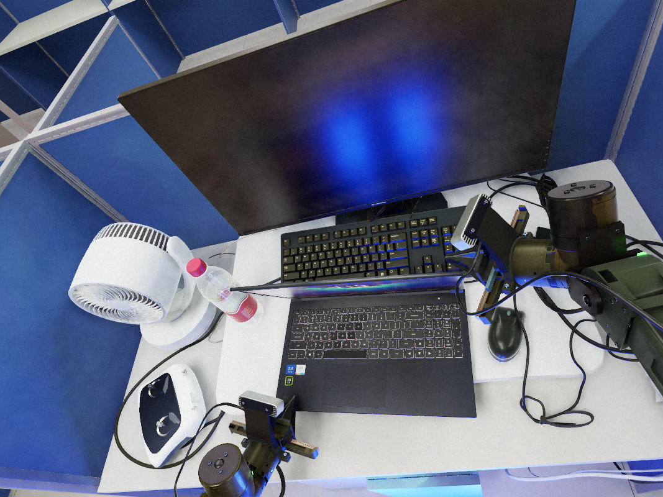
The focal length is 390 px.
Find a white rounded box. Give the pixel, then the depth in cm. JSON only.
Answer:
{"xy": [166, 397], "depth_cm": 82.8}

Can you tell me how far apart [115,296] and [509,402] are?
77.8cm

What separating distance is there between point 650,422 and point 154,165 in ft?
3.44

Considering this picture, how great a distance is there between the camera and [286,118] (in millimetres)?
594

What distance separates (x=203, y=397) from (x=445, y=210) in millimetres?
668

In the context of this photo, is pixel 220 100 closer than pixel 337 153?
Yes

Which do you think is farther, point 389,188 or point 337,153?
point 389,188

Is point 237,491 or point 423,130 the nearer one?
point 237,491

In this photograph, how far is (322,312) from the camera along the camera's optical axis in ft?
2.63

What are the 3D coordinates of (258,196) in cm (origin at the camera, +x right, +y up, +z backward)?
(-13.8, 9.8, -73.8)

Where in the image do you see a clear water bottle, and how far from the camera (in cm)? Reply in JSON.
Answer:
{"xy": [218, 282], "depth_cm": 73.2}

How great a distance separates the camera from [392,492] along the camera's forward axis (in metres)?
0.82

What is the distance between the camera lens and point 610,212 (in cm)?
37.7

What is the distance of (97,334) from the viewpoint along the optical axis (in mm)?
902

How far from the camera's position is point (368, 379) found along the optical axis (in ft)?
2.30

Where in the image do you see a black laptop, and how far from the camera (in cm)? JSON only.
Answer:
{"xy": [333, 330], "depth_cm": 77.3}

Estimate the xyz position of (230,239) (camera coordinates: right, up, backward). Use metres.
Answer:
(-0.288, 0.026, -1.115)

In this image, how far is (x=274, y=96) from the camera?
56.2 centimetres

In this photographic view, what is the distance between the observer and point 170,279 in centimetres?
84.3

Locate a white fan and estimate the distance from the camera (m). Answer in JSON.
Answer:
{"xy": [134, 268], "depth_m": 0.781}

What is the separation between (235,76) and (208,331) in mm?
641
